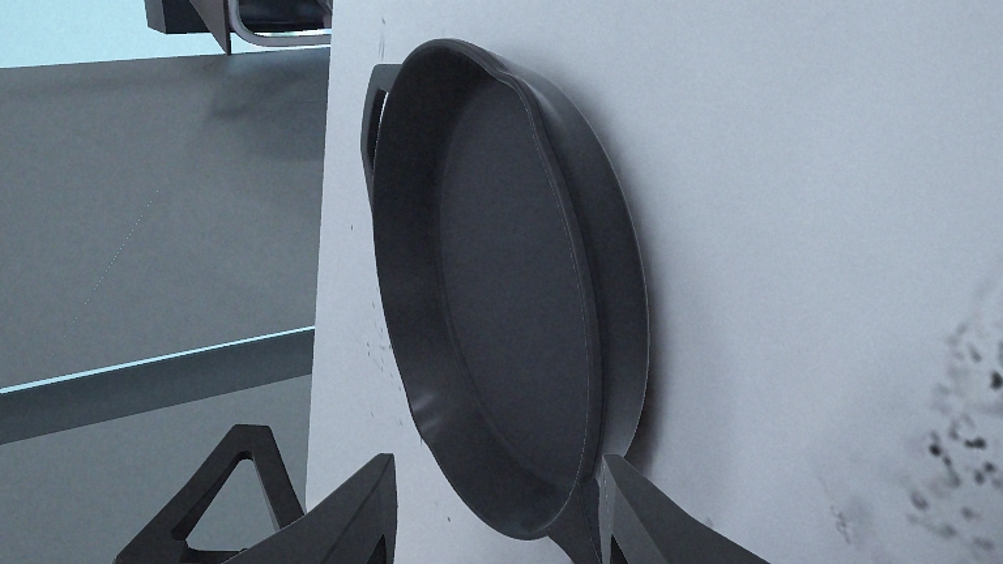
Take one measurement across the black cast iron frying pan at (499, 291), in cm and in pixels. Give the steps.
Actual size ≈ 19.7 cm
Edge pixels: (472, 43), (555, 542)
Size in the image = √((555 − 472)² + (542 − 43)²) = 506 px
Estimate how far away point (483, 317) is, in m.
0.427
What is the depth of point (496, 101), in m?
0.373
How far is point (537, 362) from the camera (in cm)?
38.2
